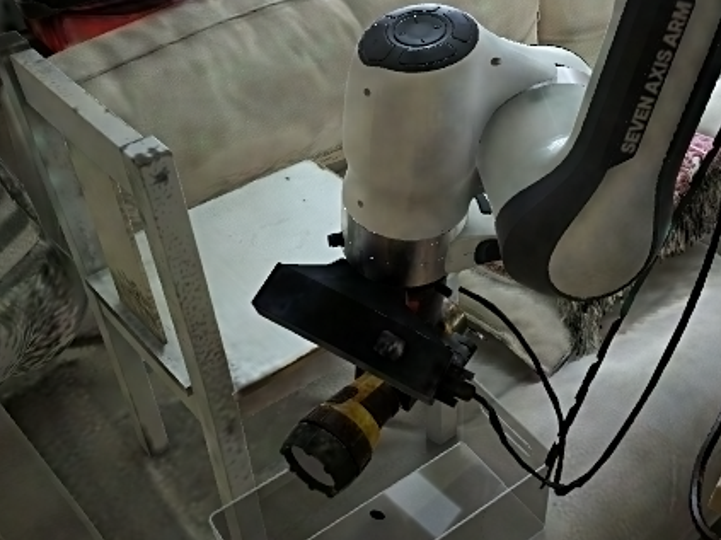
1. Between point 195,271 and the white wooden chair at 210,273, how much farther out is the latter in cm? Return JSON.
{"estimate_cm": 22.0}
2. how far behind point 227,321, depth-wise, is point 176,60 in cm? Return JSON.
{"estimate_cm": 23.4}
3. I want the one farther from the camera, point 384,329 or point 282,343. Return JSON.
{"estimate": "point 282,343"}
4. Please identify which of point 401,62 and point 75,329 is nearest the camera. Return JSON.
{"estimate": "point 401,62"}
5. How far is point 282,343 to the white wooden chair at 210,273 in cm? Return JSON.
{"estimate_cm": 13.2}
